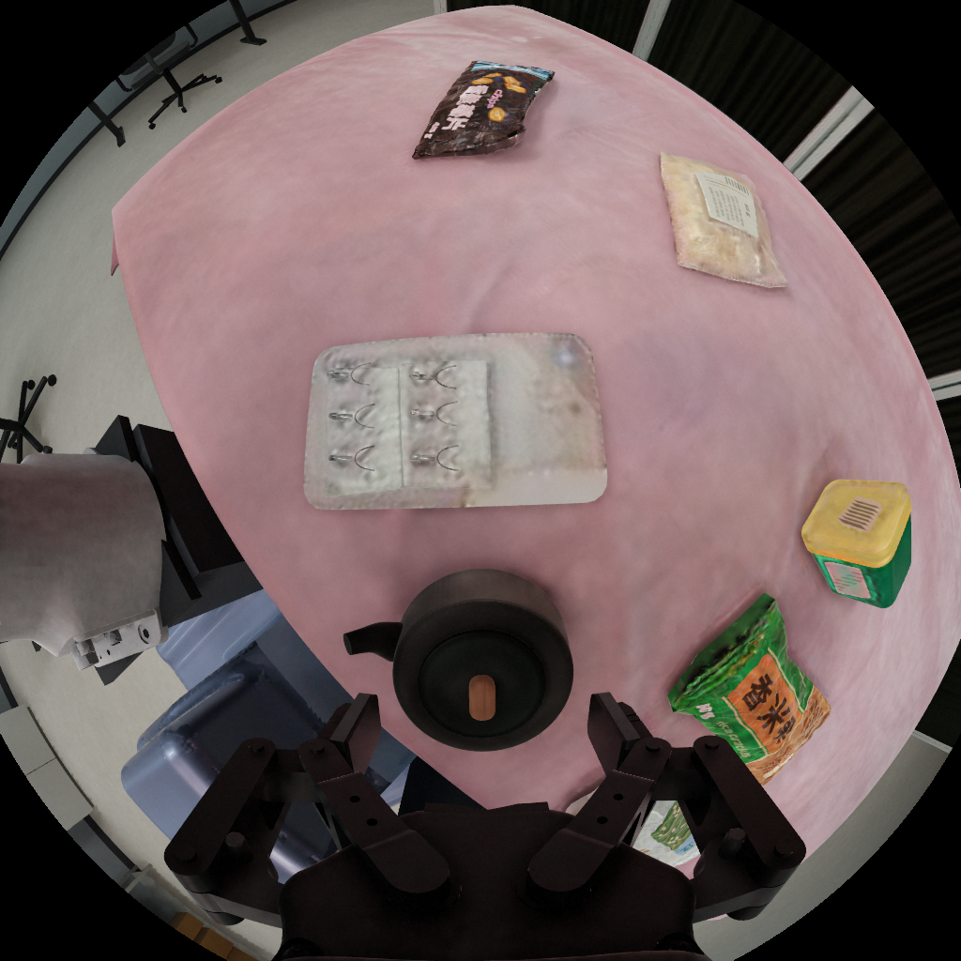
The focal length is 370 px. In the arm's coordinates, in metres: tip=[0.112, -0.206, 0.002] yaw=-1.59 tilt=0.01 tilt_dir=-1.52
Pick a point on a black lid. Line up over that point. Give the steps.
Black lid: pixel (453, 678)
Spot straight below the gripper: (483, 704)
Gap right in the image: about -0.013 m
Gap up in the image: about 0.008 m
Image right, in the arm's axes = (cos(yaw), sin(yaw)) = (cos(-1.59), sin(-1.59)) = (-0.019, -1.000)
Image up, in the arm's axes = (-sin(yaw), cos(yaw)) = (1.000, -0.019)
Move = gap right * image right + gap up * image up = -0.013 * (-0.019, -1.000) + 0.008 * (1.000, -0.019) = (0.008, 0.013) m
New position = tip + move = (0.112, -0.206) + (0.008, 0.013) = (0.120, -0.193) m
Length of the move = sqrt(0.008^2 + 0.013^2) = 0.015 m
Lined up already (within 0.02 m)? 0.015 < 0.02, so yes
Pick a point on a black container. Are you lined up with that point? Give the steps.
Black container: pixel (431, 622)
Spot straight below the gripper: (483, 704)
Gap right in the image: about -0.023 m
Gap up in the image: about 0.033 m
Image right, in the arm's axes = (cos(yaw), sin(yaw)) = (cos(-1.59), sin(-1.59)) = (-0.019, -1.000)
Image up, in the arm's axes = (-sin(yaw), cos(yaw)) = (1.000, -0.019)
Move = gap right * image right + gap up * image up = -0.023 * (-0.019, -1.000) + 0.033 * (1.000, -0.019) = (0.033, 0.022) m
New position = tip + move = (0.112, -0.206) + (0.033, 0.022) = (0.145, -0.184) m
Length of the move = sqrt(0.033^2 + 0.022^2) = 0.040 m
Lined up (within 0.02 m)? 0.040 >= 0.02, so no
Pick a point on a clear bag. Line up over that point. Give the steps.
Clear bag: pixel (731, 202)
Spot straight below the gripper: (483, 704)
Gap right in the image: about 0.208 m
Gap up in the image: about 0.326 m
Image right, in the arm's axes = (cos(yaw), sin(yaw)) = (cos(-1.59), sin(-1.59)) = (-0.019, -1.000)
Image up, in the arm's axes = (-sin(yaw), cos(yaw)) = (1.000, -0.019)
Move = gap right * image right + gap up * image up = 0.208 * (-0.019, -1.000) + 0.326 * (1.000, -0.019) = (0.322, -0.214) m
New position = tip + move = (0.112, -0.206) + (0.322, -0.214) = (0.434, -0.420) m
Length of the move = sqrt(0.322^2 + (-0.214)^2) = 0.387 m
Lined up already (within 0.02 m)? 0.387 >= 0.02, so no
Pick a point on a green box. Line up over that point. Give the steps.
Green box: pixel (867, 587)
Spot straight below the gripper: (483, 704)
Gap right in the image: about 0.283 m
Gap up in the image: about 0.016 m
Image right, in the arm's axes = (cos(yaw), sin(yaw)) = (cos(-1.59), sin(-1.59)) = (-0.019, -1.000)
Image up, in the arm's axes = (-sin(yaw), cos(yaw)) = (1.000, -0.019)
Move = gap right * image right + gap up * image up = 0.283 * (-0.019, -1.000) + 0.016 * (1.000, -0.019) = (0.011, -0.283) m
New position = tip + move = (0.112, -0.206) + (0.011, -0.283) = (0.123, -0.489) m
Length of the move = sqrt(0.011^2 + (-0.283)^2) = 0.283 m
Lined up already (within 0.02 m)? 0.283 >= 0.02, so no
